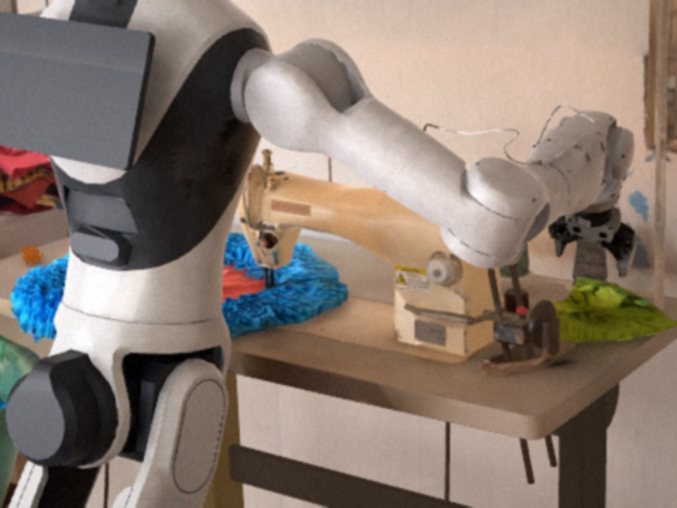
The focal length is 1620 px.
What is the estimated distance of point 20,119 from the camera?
81.96 inches

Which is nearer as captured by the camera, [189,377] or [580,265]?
[189,377]

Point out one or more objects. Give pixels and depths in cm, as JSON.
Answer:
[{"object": "bobbin winder", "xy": [545, 330], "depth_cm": 236.4}]

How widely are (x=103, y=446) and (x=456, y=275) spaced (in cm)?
58.1

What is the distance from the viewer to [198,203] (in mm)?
2133

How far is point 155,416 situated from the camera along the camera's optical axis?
7.132 ft

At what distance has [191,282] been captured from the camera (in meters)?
2.168

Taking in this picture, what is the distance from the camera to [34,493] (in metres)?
2.238

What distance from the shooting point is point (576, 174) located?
6.864 feet

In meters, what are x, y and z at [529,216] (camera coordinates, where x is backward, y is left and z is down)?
(-1.958, -0.231, -0.045)

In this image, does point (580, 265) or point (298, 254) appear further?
point (298, 254)

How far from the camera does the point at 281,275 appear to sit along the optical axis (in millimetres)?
2738

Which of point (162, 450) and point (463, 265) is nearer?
point (162, 450)

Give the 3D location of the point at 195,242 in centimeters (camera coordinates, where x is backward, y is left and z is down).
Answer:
(-215.7, 19.1, -1.6)

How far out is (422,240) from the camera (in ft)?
7.849

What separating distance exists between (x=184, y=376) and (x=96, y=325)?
0.451ft

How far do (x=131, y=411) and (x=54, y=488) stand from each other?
0.228m

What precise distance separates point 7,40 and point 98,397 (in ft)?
1.578
